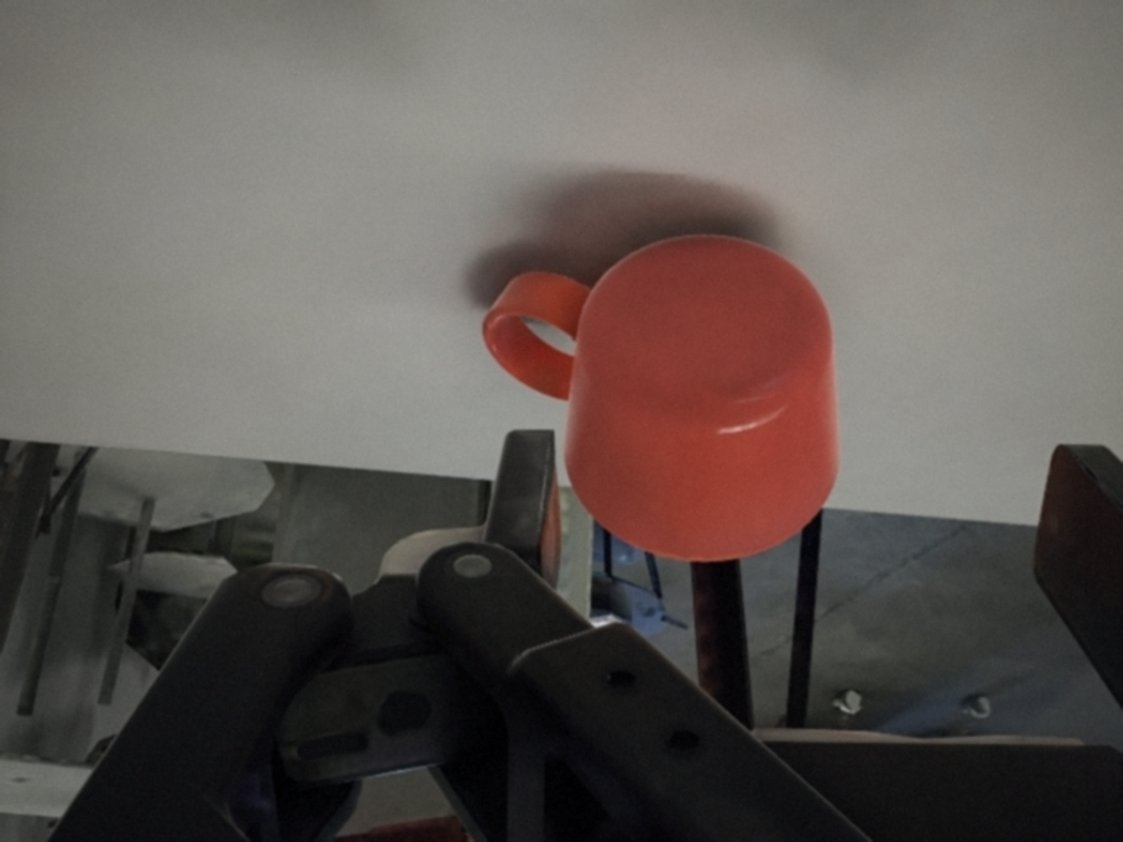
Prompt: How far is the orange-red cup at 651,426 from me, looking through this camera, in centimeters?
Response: It's roughly 20.1 cm from the lens.

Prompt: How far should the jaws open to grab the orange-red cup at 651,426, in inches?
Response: Around 2.1 in across.

